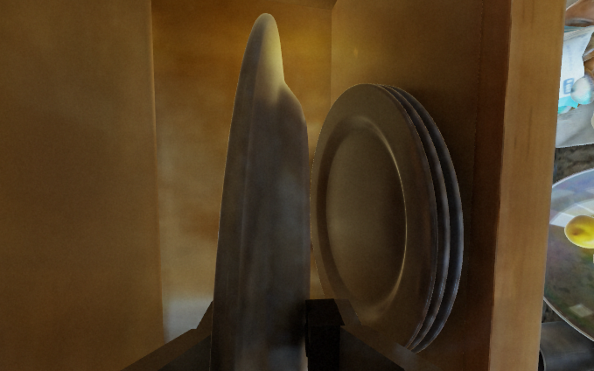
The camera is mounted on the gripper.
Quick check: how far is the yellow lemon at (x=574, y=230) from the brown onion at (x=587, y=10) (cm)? Close to 38.2cm.
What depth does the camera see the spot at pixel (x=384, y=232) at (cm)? I'd say 22.1cm.
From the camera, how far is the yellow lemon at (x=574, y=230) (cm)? Maybe 43.3cm.
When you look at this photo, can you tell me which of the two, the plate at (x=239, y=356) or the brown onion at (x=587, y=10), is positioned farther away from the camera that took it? The brown onion is further away.
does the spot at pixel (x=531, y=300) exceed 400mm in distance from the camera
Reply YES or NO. NO
